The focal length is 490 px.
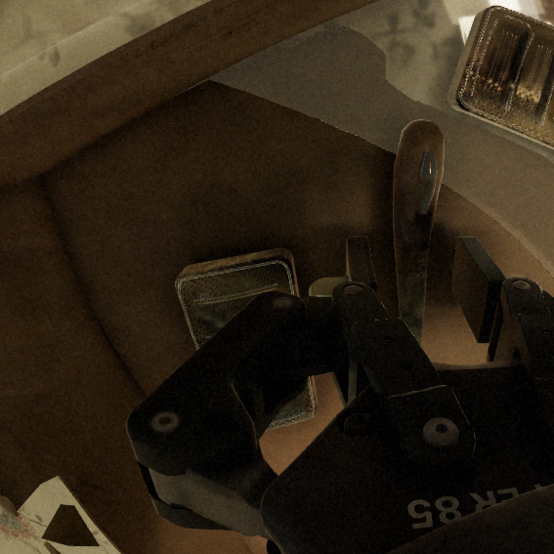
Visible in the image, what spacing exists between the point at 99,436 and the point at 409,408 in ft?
0.493

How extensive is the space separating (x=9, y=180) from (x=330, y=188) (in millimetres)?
119

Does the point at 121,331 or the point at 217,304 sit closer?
the point at 217,304

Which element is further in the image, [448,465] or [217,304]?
[217,304]

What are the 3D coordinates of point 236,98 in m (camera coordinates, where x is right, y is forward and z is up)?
(-0.015, 0.167, 0.064)

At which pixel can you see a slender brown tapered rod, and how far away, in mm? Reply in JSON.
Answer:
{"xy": [411, 233], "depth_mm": 158}

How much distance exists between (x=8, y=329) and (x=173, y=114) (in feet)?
0.322

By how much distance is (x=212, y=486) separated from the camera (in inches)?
3.15

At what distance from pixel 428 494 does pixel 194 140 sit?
0.477 feet

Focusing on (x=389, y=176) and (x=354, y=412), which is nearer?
(x=354, y=412)

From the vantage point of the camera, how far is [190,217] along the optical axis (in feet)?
0.608

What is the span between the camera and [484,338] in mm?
138

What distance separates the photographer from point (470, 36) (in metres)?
0.143

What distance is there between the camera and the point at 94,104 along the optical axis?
10.9 cm

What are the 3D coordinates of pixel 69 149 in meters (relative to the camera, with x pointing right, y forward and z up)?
(-0.077, 0.165, 0.045)

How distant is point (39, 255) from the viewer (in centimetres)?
17.8

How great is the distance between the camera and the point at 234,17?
0.083m

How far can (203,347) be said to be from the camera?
105 mm
